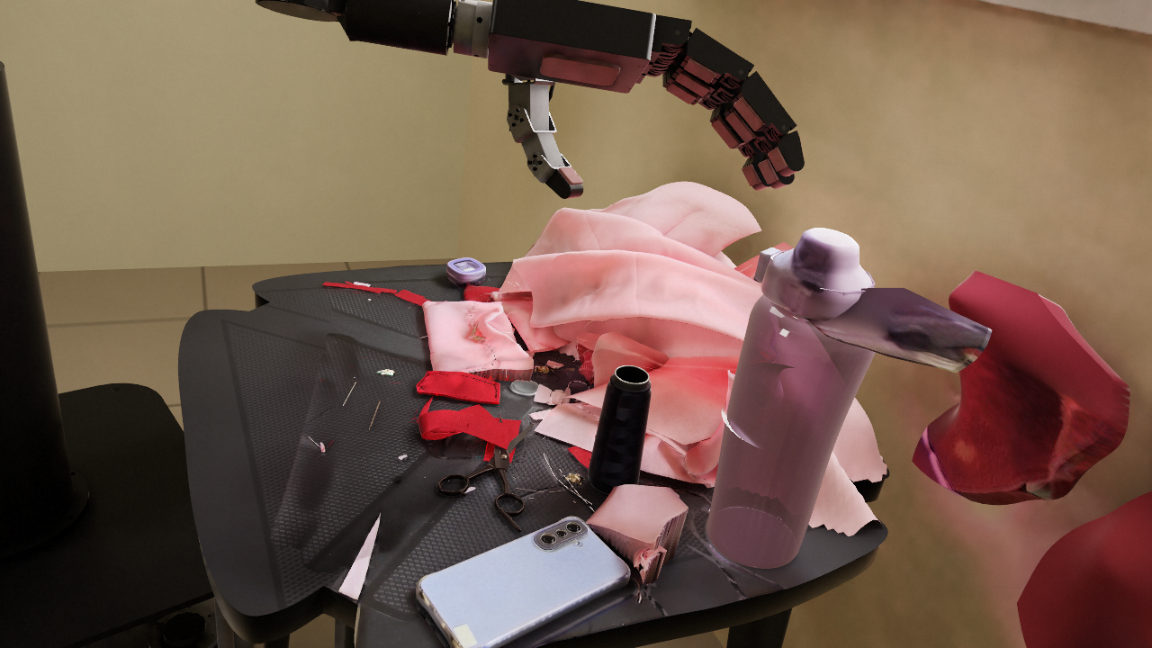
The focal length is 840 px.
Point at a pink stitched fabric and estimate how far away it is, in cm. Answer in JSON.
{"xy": [459, 349], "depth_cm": 102.3}
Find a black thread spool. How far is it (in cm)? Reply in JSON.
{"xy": [613, 434], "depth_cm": 79.8}
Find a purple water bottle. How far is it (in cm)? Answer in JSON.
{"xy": [767, 465], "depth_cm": 72.2}
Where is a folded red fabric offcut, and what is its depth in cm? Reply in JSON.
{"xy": [448, 426], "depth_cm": 86.0}
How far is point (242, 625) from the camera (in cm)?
65.6
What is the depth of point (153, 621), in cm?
111.9
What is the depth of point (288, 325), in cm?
105.3
